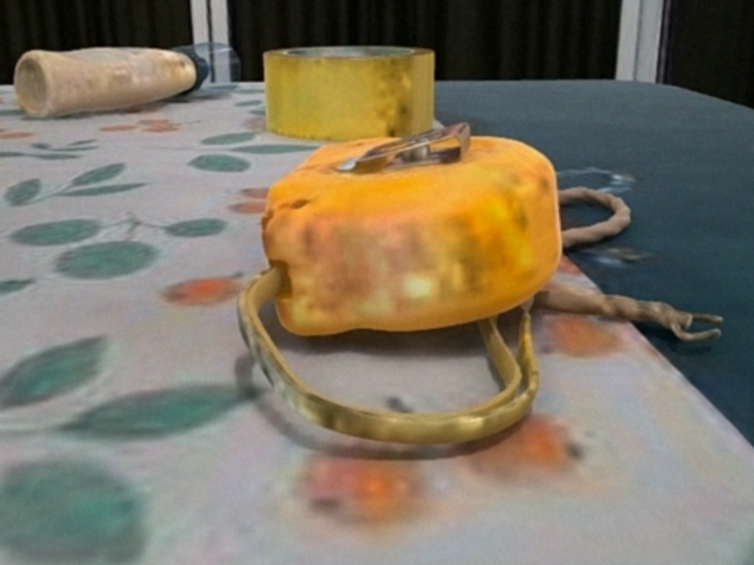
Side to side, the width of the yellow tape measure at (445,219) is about 2.6 in.
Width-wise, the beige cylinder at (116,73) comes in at 1.7 in.
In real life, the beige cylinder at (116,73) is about 5.0 in long.
